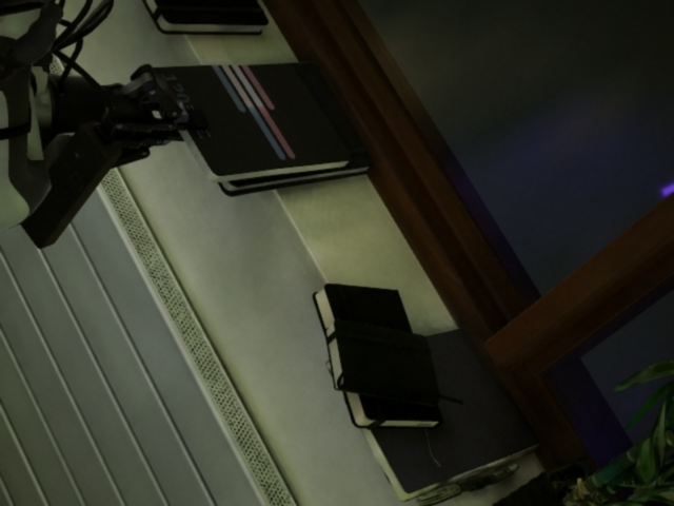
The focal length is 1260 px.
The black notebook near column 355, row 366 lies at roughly 1.11 m from the camera.
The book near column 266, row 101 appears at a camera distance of 1.27 m.
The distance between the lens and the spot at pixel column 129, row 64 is 1.38 m.
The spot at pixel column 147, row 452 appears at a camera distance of 1.38 m.
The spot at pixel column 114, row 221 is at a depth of 1.36 m.
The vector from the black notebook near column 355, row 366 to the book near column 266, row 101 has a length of 0.31 m.
